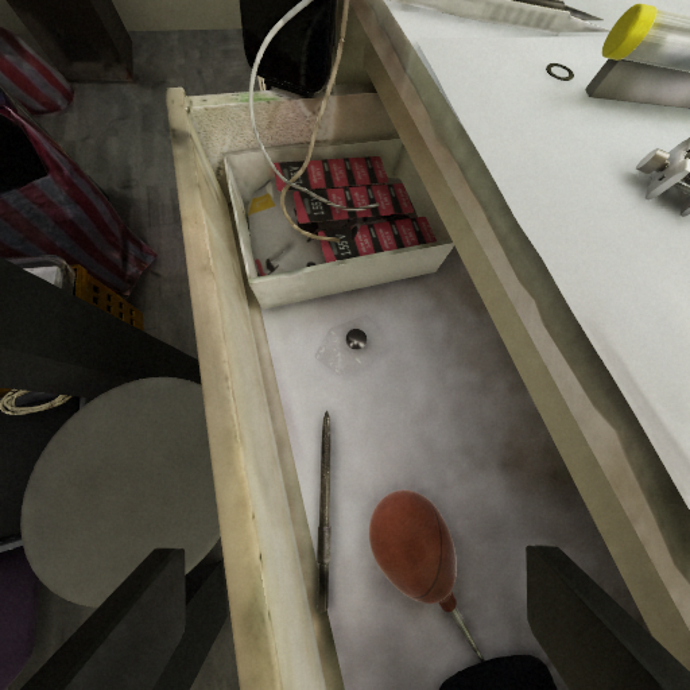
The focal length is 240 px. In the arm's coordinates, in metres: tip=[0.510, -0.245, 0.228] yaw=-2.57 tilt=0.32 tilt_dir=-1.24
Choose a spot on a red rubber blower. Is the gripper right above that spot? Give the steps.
Red rubber blower: at (403, 538)
Where the gripper would land: (334, 464)
Gap right in the picture ≈ 0.044 m
Gap up in the picture ≈ -0.038 m
Picture right, in the arm's axes = (cos(yaw), sin(yaw)) = (cos(-2.57), sin(-2.57)) = (-0.841, -0.541)
Picture up, in the arm's axes = (-sin(yaw), cos(yaw)) = (0.541, -0.841)
Move = gap right * picture right + gap up * picture up = 0.044 * (-0.841, -0.541) + (-0.038) * (0.541, -0.841) = (-0.058, 0.008) m
New position = tip + move = (0.510, -0.245) + (-0.058, 0.008) = (0.452, -0.237) m
Length of the move = sqrt((-0.058)^2 + 0.008^2) = 0.059 m
Lined up (within 0.02 m)? 0.059 >= 0.02, so no
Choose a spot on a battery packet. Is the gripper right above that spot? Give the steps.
Battery packet: at (388, 204)
Where the gripper would land: (334, 464)
Gap right in the picture ≈ 0.054 m
Gap up in the picture ≈ 0.269 m
Picture right, in the arm's axes = (cos(yaw), sin(yaw)) = (cos(-2.57), sin(-2.57)) = (-0.841, -0.541)
Picture up, in the arm's axes = (-sin(yaw), cos(yaw)) = (0.541, -0.841)
Move = gap right * picture right + gap up * picture up = 0.054 * (-0.841, -0.541) + 0.269 * (0.541, -0.841) = (0.100, -0.255) m
New position = tip + move = (0.510, -0.245) + (0.100, -0.255) = (0.610, -0.500) m
Length of the move = sqrt(0.100^2 + (-0.255)^2) = 0.274 m
Lined up (within 0.02 m)? 0.274 >= 0.02, so no
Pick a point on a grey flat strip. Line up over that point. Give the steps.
Grey flat strip: at (605, 81)
Where the gripper would land: (334, 464)
Gap right in the picture ≈ 0.133 m
Gap up in the picture ≈ 0.206 m
Picture right, in the arm's axes = (cos(yaw), sin(yaw)) = (cos(-2.57), sin(-2.57)) = (-0.841, -0.541)
Picture up, in the arm's axes = (-sin(yaw), cos(yaw)) = (0.541, -0.841)
Move = gap right * picture right + gap up * picture up = 0.133 * (-0.841, -0.541) + 0.206 * (0.541, -0.841) = (0.000, -0.245) m
New position = tip + move = (0.510, -0.245) + (0.000, -0.245) = (0.510, -0.490) m
Length of the move = sqrt(0.000^2 + (-0.245)^2) = 0.245 m
Lined up to begin with (within 0.02 m)? 0.245 >= 0.02, so no
